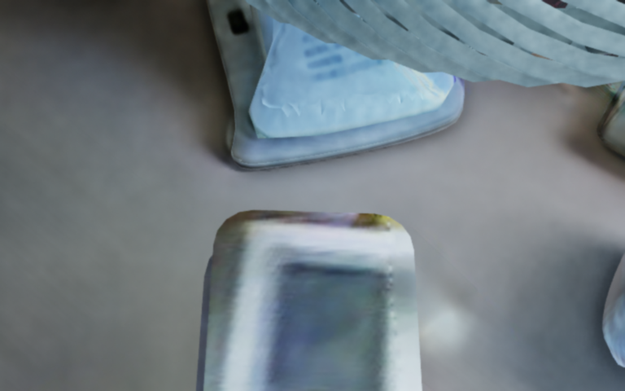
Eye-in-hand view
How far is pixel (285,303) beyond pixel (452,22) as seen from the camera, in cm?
4.8 cm.
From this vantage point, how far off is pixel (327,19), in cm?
16.0 cm.
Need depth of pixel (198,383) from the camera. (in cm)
19.8 cm.
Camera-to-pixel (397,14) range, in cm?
13.9 cm.
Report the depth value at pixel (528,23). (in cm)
17.2 cm.
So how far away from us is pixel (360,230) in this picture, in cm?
19.3 cm.
